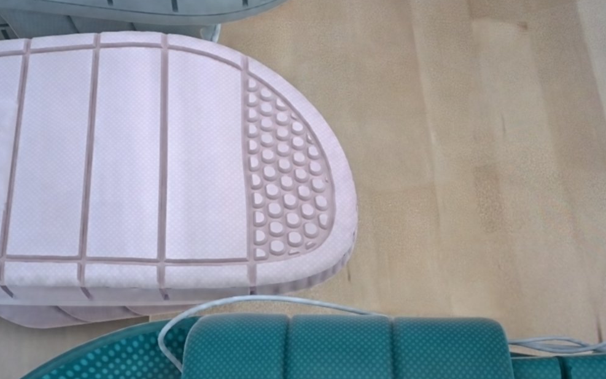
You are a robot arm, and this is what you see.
**Which of pixel (204, 108) and pixel (563, 190) is at the greater distance from the camera?**
pixel (563, 190)

**how far away is pixel (190, 199) from the camera in this shot
Report lengths in centimetres. Leave out the unit.**
22.1

**Depth to pixel (58, 122), please. Report lengths in centimetres. Leave out the unit.**
22.9

**What is the depth value of pixel (123, 354)? Report lengths in centimetres. Leave out the unit.**
18.1

**Distance, pixel (190, 199) to pixel (58, 122)? Report lengths in centimetres. Leave out the unit.**
5.2

**Let me know the depth of pixel (58, 249). Report lengths in centimetres. Leave out the unit.**
20.9

**Measure the straight-line distance from pixel (123, 354) to pixel (0, 358). Report lengths in centimetres. Leave out the unit.**
10.0

